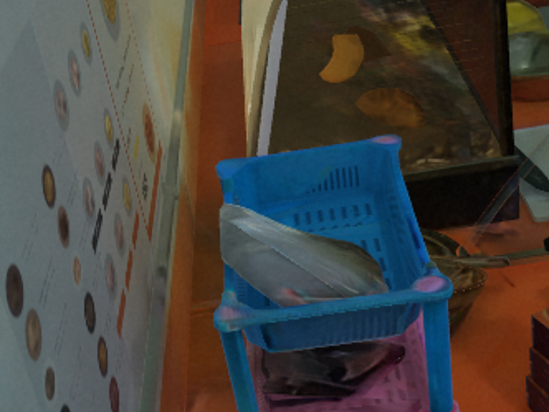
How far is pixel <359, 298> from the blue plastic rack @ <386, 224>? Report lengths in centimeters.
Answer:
about 21.4 cm
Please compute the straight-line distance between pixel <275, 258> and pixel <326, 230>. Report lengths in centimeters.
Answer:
about 18.0 cm
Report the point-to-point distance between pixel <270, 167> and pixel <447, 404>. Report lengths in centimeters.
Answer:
about 33.4 cm
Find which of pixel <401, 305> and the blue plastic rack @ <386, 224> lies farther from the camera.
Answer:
the blue plastic rack @ <386, 224>
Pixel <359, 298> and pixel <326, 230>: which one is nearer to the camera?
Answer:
pixel <359, 298>
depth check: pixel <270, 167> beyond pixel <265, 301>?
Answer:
yes
